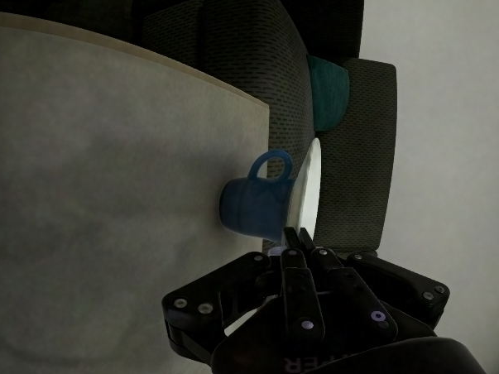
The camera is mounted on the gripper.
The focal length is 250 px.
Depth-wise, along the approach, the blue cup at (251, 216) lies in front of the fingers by 0.045 m.
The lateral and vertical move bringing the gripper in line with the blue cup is 0.029 m to the left and 0.001 m up.
